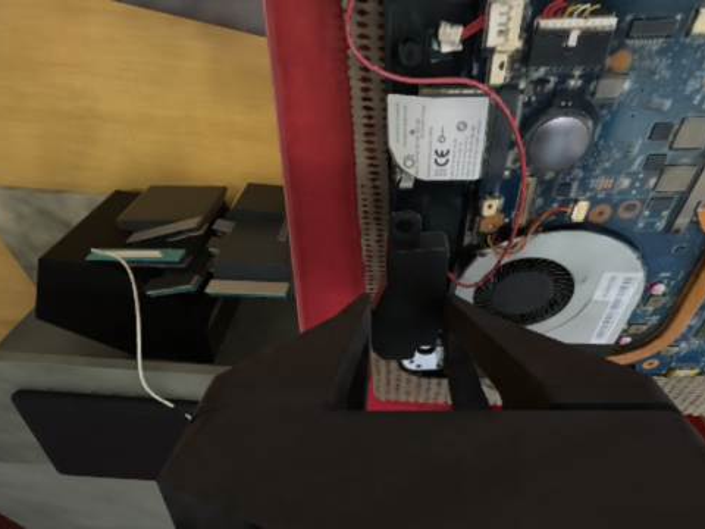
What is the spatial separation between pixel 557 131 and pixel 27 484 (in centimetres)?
153.6

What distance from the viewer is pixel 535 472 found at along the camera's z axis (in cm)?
4.5

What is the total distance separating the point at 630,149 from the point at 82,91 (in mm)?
1274

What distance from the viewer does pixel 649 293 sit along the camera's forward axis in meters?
0.161

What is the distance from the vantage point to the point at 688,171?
123 millimetres

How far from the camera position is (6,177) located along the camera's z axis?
1251mm

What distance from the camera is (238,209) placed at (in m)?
1.031

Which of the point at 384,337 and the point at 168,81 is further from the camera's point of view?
the point at 168,81

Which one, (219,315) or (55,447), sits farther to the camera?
(219,315)

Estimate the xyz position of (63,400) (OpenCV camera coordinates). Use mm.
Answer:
(-526, 250, 761)

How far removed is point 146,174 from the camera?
119.1cm

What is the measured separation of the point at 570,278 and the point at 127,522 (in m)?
1.647

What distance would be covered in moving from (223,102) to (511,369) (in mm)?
1109

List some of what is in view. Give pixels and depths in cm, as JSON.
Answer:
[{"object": "black laptop speaker", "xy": [397, 326], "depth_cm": 13.5}, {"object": "flat black rectangle", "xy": [97, 444], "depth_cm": 87.1}]

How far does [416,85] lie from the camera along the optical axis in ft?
0.408

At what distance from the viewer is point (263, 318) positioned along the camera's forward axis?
1369 millimetres

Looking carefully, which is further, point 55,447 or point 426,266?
point 55,447

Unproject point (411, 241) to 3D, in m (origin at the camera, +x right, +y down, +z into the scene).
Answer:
(0.018, -0.007, 0.114)
